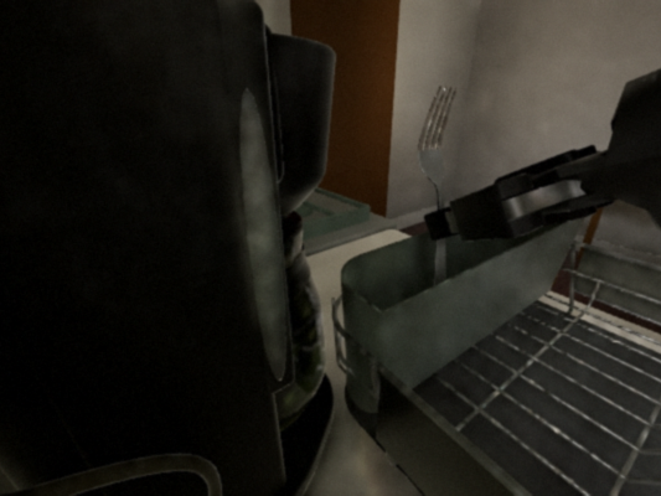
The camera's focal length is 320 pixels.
Q: Please report the distance between the lens and the fork at (425, 161). Use inches. Return JSON.
A: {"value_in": 9.5}
Q: From where the camera sits, does the dish rack at (403, 444) lie nearer than the spot at (99, 164)? Return JSON.
A: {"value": false}
Q: Could you check if the spot at (438, 478) is closer to the camera than 4 inches? Return JSON.
A: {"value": false}
